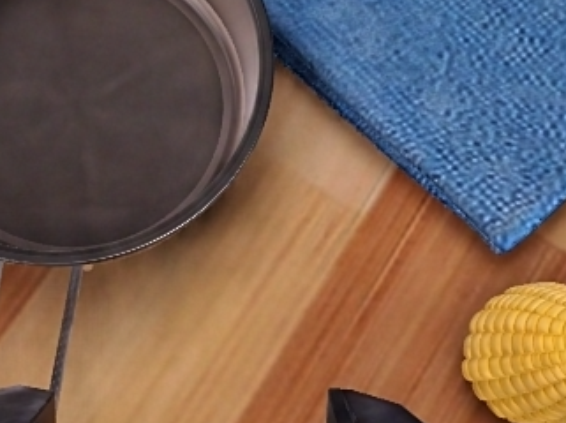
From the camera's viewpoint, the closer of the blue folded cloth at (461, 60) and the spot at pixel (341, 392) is the spot at pixel (341, 392).
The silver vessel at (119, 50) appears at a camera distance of 21 centimetres.
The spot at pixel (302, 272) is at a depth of 20 centimetres.
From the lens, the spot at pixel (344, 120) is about 21 centimetres away.
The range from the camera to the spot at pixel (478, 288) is 21 centimetres.
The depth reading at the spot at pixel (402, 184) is 21 centimetres.
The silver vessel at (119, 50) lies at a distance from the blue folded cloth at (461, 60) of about 9 centimetres.
